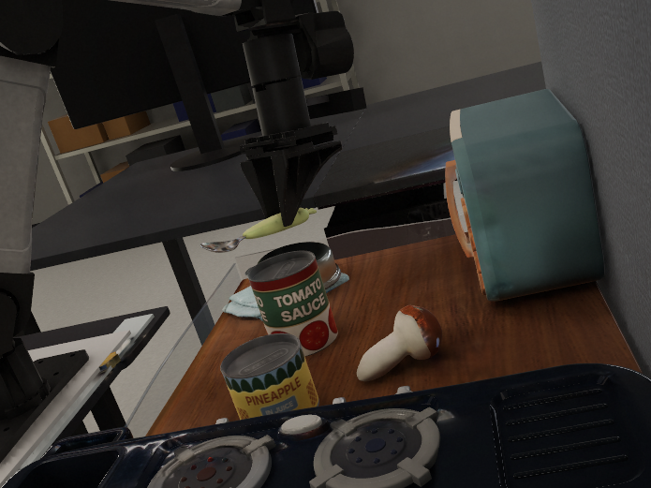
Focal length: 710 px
[request] Which one's nearer, the spoon near (255, 230) or the teal toy microwave near (522, 239)?
[reply] the teal toy microwave
[request] From where this photo was taken, how far away is the tomato sauce can near (288, 287), in millimeters?
[reply] 647 millimetres
[request] the depth at the toy mushroom near (411, 331), in millimeters?
[reply] 573 millimetres
[request] In the actual world, the toy mushroom near (411, 331) is how far from the teal toy microwave near (522, 239), in millimeters?
[reply] 130 millimetres
[request] Is the gap between the camera and the spot at pixel (12, 256) smaller than 440 millimetres?
[reply] nope
[request] Need depth of the spot at pixel (517, 310) from the camera. In millimeters, please.
[reply] 638 millimetres
[request] Measure the spot at pixel (21, 446) to the spot at pixel (255, 191), straight line. In millimeters, please.
[reply] 350 millimetres
[request] depth from camera for the spot at pixel (39, 0)
In millimeters, please.
[reply] 645 millimetres
